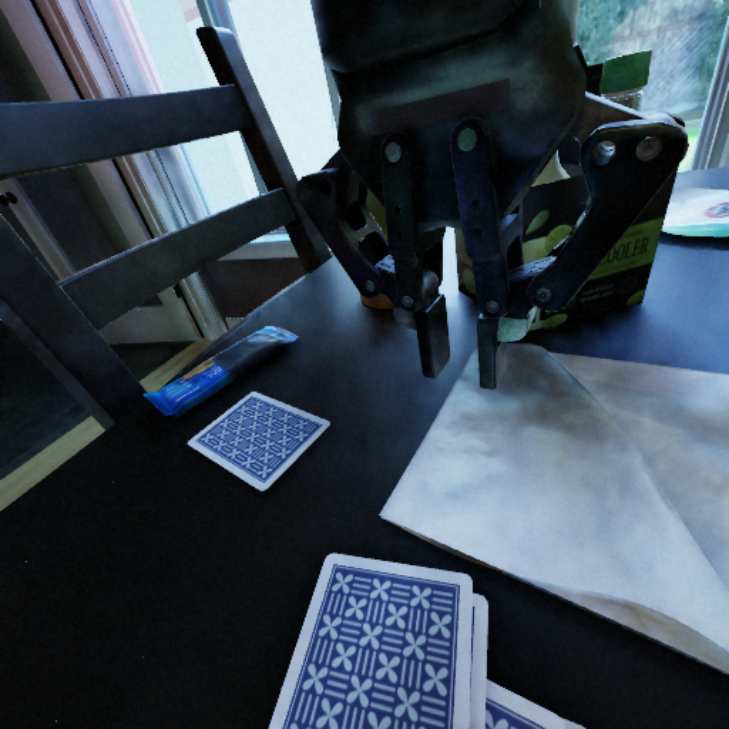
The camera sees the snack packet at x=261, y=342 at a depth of 35.4 cm.
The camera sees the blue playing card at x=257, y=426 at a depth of 26.9 cm.
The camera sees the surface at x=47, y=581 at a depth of 20.1 cm.
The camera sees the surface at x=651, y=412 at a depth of 20.6 cm.
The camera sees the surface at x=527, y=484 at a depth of 18.6 cm.
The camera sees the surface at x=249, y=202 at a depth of 49.9 cm.
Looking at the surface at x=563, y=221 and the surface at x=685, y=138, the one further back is the surface at x=563, y=221.
